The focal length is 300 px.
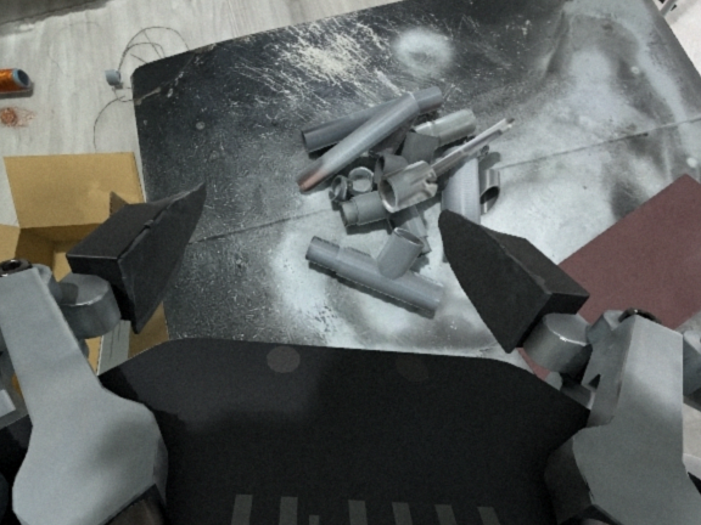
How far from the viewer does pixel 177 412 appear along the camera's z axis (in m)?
0.03

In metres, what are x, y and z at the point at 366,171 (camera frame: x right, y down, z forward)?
(0.010, -0.088, 0.300)

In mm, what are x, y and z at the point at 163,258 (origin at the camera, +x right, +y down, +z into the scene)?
(-54, -1, 78)

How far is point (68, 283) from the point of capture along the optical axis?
0.06 m

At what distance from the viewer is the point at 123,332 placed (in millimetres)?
351

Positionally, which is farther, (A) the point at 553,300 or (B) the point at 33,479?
(A) the point at 553,300

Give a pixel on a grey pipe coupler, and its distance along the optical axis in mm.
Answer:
(466,124), 308 mm

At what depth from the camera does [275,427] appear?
3.6 centimetres

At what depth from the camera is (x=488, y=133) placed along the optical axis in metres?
0.29

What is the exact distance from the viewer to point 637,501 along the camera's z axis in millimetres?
32

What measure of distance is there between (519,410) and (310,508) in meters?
0.03

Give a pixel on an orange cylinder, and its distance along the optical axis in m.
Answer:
(12, 75), 0.507 m

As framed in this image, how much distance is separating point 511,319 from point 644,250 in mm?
329

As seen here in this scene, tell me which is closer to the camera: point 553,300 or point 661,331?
point 661,331

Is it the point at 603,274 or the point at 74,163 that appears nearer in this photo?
the point at 603,274

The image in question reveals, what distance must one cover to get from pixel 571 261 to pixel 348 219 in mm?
209

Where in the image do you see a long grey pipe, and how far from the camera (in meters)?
(379,130), 0.271 meters

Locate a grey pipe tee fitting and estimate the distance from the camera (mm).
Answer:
(425,297), 262 mm

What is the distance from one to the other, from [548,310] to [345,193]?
0.722 feet

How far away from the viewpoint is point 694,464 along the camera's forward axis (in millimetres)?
362

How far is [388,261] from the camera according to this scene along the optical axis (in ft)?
0.83

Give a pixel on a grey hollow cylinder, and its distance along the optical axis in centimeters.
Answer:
(413, 190), 24.9 centimeters
